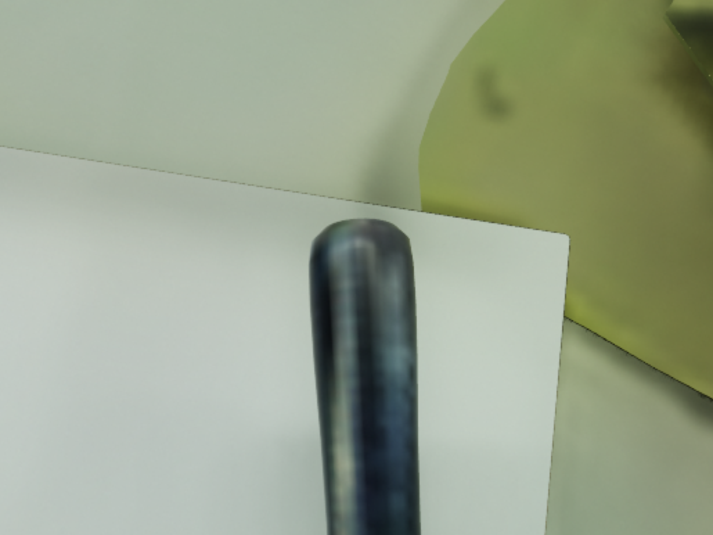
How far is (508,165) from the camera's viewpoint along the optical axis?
0.558 ft

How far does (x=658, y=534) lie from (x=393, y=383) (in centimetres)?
8.4

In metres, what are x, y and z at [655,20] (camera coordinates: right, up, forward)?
(0.072, 0.059, 0.178)

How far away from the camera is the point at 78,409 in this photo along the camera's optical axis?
0.511 ft

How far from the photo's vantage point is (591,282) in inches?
6.40

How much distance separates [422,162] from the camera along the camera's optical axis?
17.1cm

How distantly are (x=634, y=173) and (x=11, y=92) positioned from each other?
147 mm

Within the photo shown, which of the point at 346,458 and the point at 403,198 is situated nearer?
the point at 346,458

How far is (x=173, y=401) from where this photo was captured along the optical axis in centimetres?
15.6

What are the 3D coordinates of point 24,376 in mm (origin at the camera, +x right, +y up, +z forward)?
(-71, -23, 158)

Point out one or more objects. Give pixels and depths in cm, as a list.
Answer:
- small dark hammer [357,488]: 9.5 cm

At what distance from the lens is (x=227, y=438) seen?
15.4 cm

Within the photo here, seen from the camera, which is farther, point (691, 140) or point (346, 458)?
point (691, 140)

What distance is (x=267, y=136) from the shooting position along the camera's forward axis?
17.3 centimetres

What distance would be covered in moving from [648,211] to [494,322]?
1.68 inches

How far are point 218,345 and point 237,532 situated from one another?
0.04 m

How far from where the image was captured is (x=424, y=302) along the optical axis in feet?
0.53
